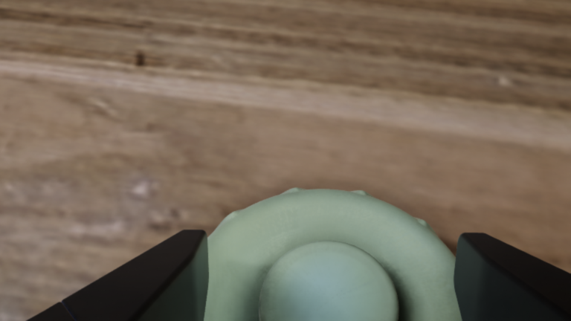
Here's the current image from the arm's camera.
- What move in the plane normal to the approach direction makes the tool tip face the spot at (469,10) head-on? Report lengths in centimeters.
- right: 4.8 cm, up: 3.1 cm
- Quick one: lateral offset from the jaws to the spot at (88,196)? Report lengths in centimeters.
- left: 5.8 cm
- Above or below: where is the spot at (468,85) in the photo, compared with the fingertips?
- above
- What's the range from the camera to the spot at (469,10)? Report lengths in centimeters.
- 19.6 cm
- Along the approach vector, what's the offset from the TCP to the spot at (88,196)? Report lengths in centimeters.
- 4.9 cm
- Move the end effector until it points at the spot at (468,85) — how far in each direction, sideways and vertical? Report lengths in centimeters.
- right: 4.3 cm, up: 1.3 cm
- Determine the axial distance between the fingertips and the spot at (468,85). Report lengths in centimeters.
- 7.9 cm
